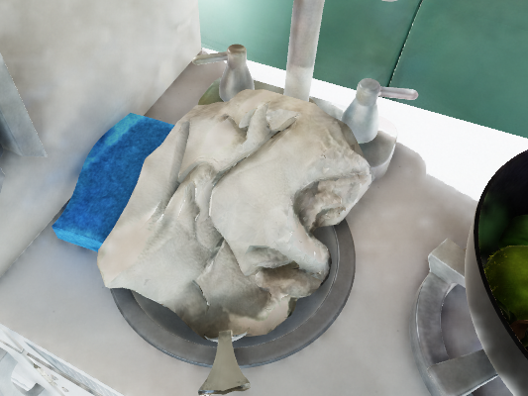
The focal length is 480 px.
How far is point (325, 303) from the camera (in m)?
0.291
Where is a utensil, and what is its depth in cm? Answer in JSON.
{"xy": [223, 376], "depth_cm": 20.8}
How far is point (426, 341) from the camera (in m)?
0.264
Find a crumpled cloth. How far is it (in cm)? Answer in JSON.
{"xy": [237, 246], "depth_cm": 31.0}
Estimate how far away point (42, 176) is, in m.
0.317
